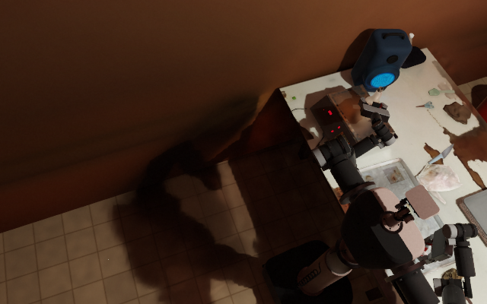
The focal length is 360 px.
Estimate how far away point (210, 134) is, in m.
2.65
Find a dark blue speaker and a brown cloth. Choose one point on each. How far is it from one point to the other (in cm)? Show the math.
Dark blue speaker: at (389, 51), depth ≈ 214.2 cm
Brown cloth: at (456, 113), depth ≈ 242.3 cm
Gap across the image ≈ 64.8 cm
Depth gap = 242.3 - 214.2 = 28.1 cm
Distance = √(gap across the image² + depth gap²) = √(64.8² + 28.1²) = 70.6 cm
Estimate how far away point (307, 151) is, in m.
3.06
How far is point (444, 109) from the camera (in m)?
2.46
